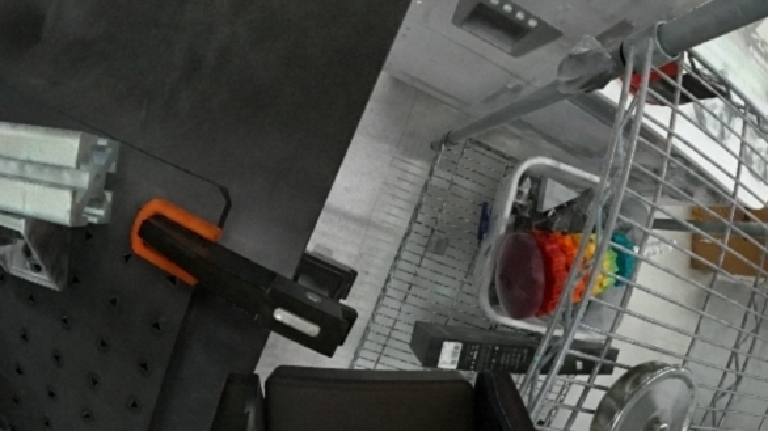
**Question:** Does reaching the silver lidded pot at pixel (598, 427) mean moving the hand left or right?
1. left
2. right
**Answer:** 2

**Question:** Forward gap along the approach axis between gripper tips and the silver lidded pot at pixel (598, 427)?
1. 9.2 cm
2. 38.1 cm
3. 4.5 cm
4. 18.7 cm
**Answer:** 1

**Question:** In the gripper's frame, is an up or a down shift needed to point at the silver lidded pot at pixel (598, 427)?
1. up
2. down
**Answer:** 2

